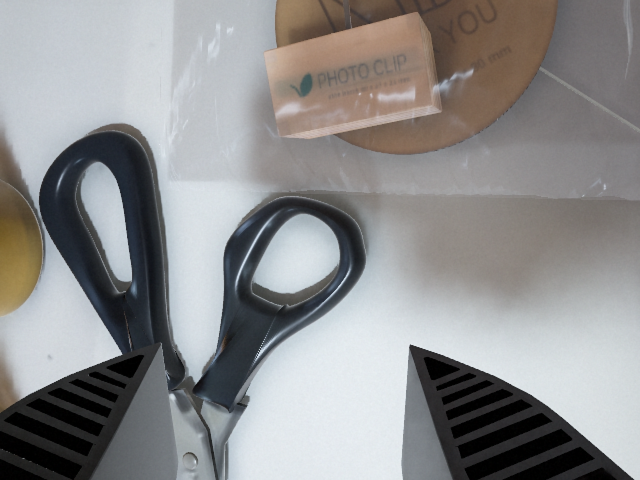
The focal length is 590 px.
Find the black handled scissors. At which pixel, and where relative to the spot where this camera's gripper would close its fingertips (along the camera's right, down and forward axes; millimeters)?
(223,381), offset (-26, 19, 97)

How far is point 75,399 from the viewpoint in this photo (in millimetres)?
75

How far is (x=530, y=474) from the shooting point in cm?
6.4

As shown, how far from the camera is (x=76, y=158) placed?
19.9cm

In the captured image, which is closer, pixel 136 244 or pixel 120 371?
pixel 120 371

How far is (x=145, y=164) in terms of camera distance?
0.196m

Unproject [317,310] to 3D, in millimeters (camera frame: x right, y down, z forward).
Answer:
(-1, 21, 177)

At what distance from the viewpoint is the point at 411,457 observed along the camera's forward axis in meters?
0.085

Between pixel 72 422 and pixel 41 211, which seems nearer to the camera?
pixel 72 422

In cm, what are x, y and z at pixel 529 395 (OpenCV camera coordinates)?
(2.7, 2.0, 7.5)

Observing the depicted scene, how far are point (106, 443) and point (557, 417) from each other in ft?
0.174

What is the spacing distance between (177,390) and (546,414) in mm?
151

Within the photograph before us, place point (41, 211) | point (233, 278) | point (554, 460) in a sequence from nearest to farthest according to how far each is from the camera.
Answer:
point (554, 460)
point (233, 278)
point (41, 211)

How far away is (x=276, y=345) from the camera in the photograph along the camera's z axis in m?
0.183

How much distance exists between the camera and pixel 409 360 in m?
0.085

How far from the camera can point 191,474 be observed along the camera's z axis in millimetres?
199

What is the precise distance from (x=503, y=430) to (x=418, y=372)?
0.014m
